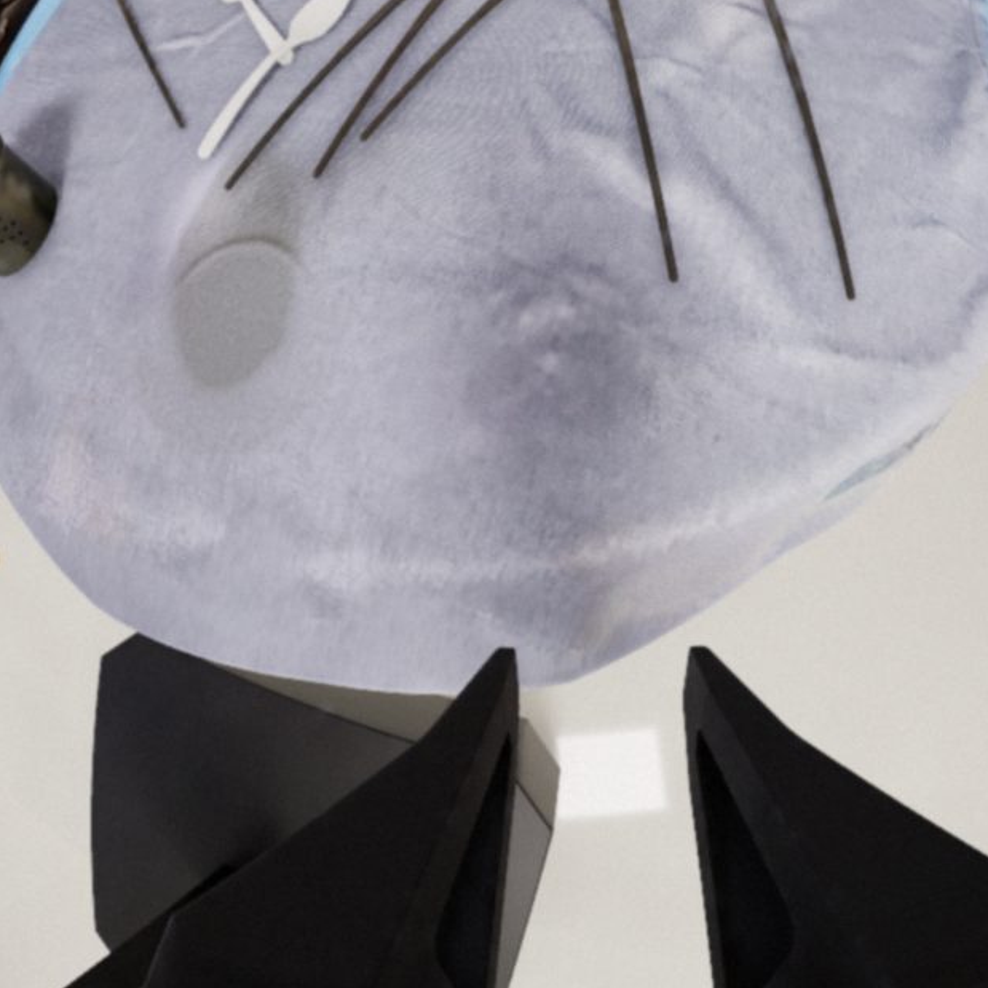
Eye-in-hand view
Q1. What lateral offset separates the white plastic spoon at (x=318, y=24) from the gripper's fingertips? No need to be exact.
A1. The arm's lateral step to align the jaws with the white plastic spoon at (x=318, y=24) is 18 centimetres left.

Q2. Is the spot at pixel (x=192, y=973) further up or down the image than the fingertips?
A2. In the image, the spot at pixel (x=192, y=973) appears further down.

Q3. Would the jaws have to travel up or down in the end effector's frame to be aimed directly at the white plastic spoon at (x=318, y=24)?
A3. In the gripper's own frame, the vertical direction toward the white plastic spoon at (x=318, y=24) is up.

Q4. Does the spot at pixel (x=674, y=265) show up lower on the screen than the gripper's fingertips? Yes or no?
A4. No.

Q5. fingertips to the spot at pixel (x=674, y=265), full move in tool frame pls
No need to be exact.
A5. Using the gripper's own axes, the move from the fingertips to the spot at pixel (x=674, y=265) is 4 centimetres right, 4 centimetres up and 22 centimetres forward.

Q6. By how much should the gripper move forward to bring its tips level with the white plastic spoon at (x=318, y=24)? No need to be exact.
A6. The approach depth from the fingertips to the white plastic spoon at (x=318, y=24) is about 33 centimetres.

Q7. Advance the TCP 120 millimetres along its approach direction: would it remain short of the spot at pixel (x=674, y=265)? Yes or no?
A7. Yes.

